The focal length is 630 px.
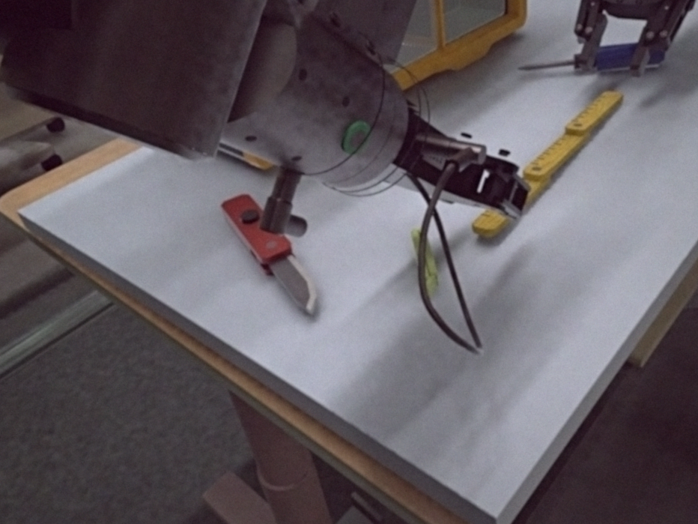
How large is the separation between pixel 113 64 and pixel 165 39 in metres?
0.014

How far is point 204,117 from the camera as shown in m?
0.168

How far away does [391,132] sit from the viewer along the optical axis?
257mm

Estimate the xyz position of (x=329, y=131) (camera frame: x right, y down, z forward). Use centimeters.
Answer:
(-0.7, -4.8, 23.1)

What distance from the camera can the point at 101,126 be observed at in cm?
15.5

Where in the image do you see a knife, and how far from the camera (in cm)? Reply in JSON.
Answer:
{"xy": [281, 265], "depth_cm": 41.8}

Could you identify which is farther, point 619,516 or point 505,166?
point 619,516

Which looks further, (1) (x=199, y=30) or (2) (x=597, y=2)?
(2) (x=597, y=2)

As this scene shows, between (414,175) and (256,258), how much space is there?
176mm

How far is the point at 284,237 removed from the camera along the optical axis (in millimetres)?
433

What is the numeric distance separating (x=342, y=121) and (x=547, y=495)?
585 millimetres

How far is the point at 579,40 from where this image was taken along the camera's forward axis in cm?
55.6

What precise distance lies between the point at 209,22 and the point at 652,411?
73.5 centimetres

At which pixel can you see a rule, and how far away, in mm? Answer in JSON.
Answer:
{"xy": [562, 152], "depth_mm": 476}

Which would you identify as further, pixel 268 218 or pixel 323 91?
pixel 268 218

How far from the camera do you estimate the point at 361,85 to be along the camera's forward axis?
23.5cm

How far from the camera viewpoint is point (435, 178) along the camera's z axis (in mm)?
310

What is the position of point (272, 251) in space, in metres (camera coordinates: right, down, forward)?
(-0.052, -0.007, 0.422)

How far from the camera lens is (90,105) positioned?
0.150m
